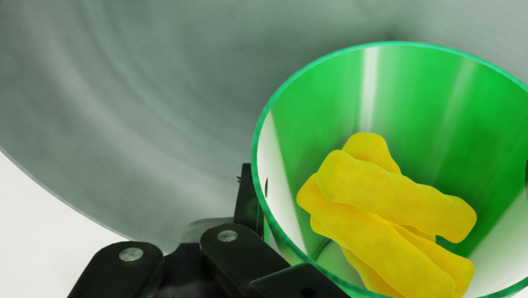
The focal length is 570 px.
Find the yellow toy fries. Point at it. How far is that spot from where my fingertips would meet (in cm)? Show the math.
Where the fingertips would meet: at (389, 180), depth: about 17.1 cm
Yellow toy fries: at (423, 210), depth: about 16.8 cm
Forward = object depth - fingertip depth = 16.8 - 17.1 = -0.3 cm
Right of the fingertips: about 0.9 cm
Down from the fingertips: about 0.8 cm
Straight-line distance = sqrt(forward^2 + right^2 + down^2) = sqrt((-0.3)^2 + 0.9^2 + 0.8^2) = 1.2 cm
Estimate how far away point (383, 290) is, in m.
0.18
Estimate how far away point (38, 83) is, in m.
0.19
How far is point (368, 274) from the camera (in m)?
0.19
